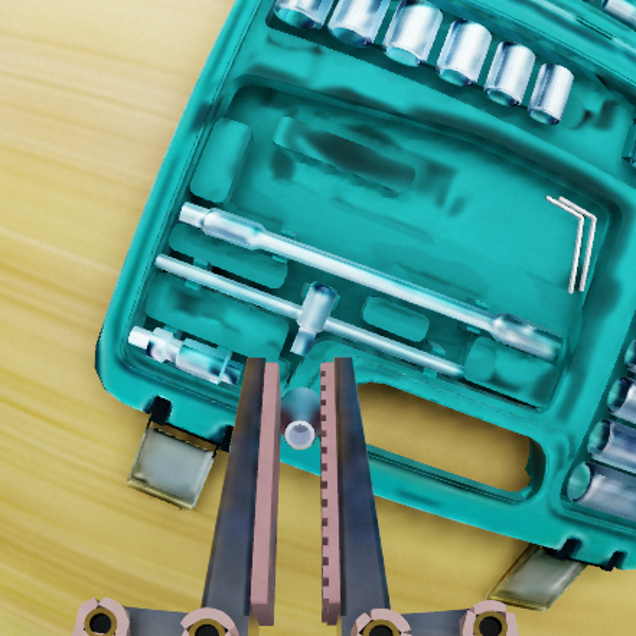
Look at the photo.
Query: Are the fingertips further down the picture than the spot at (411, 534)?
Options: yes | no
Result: no
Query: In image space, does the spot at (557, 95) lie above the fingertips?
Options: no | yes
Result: yes
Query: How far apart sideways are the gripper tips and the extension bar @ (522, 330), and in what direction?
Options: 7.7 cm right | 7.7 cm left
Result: 7.7 cm right
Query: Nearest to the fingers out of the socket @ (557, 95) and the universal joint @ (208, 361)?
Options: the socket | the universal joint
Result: the universal joint
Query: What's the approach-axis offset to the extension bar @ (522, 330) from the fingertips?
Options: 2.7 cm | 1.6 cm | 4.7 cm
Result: 4.7 cm
